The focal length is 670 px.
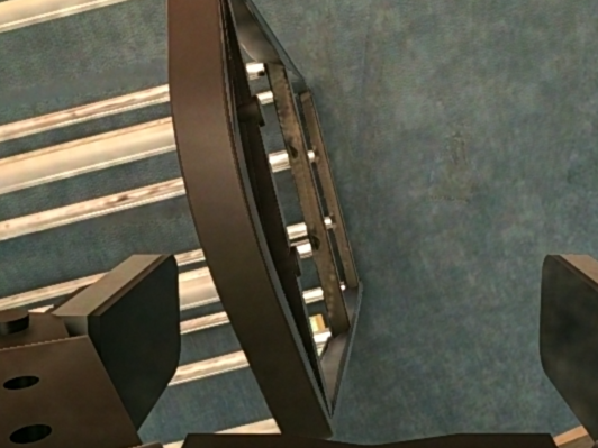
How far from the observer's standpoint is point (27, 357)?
5.9 centimetres

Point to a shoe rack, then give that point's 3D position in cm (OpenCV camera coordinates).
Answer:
(263, 280), at (-0.9, 1.4, 17.3)

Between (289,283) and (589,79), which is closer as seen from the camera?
(289,283)

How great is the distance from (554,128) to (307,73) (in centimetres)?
22.7

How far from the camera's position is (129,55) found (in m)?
0.620

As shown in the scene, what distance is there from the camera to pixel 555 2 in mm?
574

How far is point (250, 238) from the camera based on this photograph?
169mm

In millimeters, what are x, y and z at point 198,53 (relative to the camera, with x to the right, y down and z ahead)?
(-27, -46, 179)

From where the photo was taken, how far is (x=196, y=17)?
19.0 centimetres

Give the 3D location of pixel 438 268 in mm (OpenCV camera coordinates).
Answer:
(125, 40, 591)

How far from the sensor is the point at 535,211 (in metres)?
0.580

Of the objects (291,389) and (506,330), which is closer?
(291,389)

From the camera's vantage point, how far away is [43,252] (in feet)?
2.075

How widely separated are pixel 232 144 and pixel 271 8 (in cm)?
47.1

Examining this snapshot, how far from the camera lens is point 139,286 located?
10.4 centimetres

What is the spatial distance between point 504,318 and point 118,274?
52.7 cm

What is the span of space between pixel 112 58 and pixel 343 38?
0.212 m

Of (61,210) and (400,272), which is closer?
(61,210)
